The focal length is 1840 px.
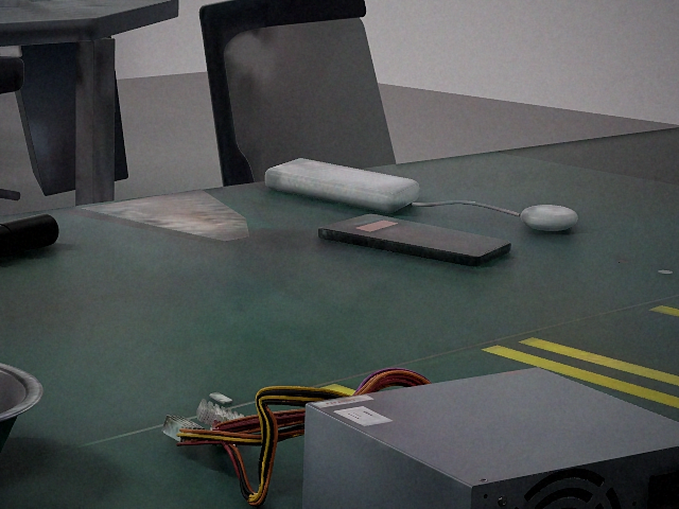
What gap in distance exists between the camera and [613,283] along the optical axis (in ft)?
5.287

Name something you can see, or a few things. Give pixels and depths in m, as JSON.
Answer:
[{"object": "white round gadget", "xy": [530, 216], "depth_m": 1.822}, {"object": "black flashlight", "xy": [24, 239], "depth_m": 1.635}]

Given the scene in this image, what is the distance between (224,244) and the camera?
171.9cm

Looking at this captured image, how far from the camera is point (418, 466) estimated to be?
33.57 inches

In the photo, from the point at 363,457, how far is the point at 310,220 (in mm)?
965

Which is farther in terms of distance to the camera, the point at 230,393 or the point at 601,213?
the point at 601,213

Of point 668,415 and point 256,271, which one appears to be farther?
point 256,271

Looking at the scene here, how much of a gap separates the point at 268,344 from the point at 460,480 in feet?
1.841

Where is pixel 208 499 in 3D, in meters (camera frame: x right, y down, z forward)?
(-0.074, 0.139, 1.041)

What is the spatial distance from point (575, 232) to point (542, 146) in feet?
1.825

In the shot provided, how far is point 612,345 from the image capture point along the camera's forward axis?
55.33 inches

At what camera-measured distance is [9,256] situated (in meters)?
1.640

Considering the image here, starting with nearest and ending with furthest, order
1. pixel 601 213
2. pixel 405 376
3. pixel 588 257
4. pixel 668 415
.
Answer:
pixel 405 376, pixel 668 415, pixel 588 257, pixel 601 213

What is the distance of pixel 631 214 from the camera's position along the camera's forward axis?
76.03 inches

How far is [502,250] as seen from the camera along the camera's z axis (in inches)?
67.01

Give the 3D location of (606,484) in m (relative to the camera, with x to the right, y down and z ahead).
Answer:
(0.126, 0.108, 0.864)

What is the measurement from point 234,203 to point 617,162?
57.0 cm

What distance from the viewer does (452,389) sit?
38.04 inches
